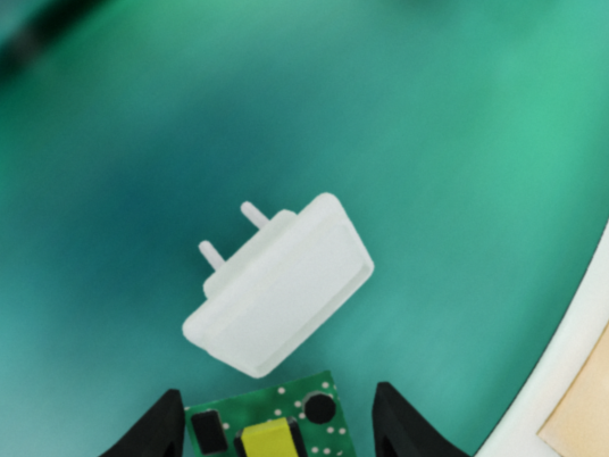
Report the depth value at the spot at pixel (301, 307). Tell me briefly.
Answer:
Depth: 11cm.
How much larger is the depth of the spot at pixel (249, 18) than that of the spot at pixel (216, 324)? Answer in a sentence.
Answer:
It's 9cm farther away.
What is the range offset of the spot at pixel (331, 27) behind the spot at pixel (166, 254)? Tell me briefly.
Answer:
3cm farther.
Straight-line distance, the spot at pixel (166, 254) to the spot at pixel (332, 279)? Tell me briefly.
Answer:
Estimated: 7cm.
